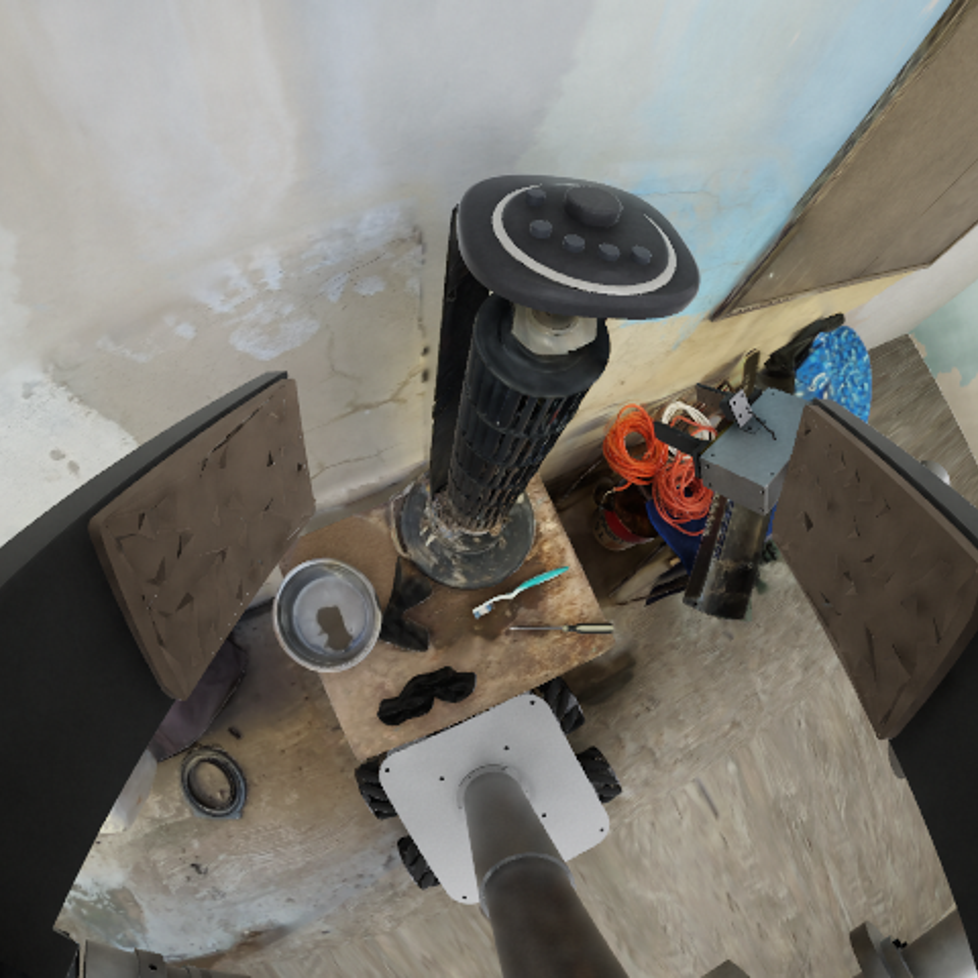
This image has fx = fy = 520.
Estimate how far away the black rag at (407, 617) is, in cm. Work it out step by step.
True size ≈ 14.0 cm
Edges: (402, 647), (417, 566)
Size in pixels = √((417 − 402)² + (647 − 566)²) = 82 px
Depth = focal length × true size ÷ size in pixels = 520 × 14.0 ÷ 82 = 88.8 cm
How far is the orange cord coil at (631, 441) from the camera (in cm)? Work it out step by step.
True size ≈ 18.1 cm
Edges: (621, 408), (644, 484)
Size in pixels = √((644 − 621)² + (484 − 408)²) = 79 px
Depth = focal length × true size ÷ size in pixels = 520 × 18.1 ÷ 79 = 119.1 cm
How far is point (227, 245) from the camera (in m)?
0.32
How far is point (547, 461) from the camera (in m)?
1.44
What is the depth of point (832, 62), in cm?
33.9
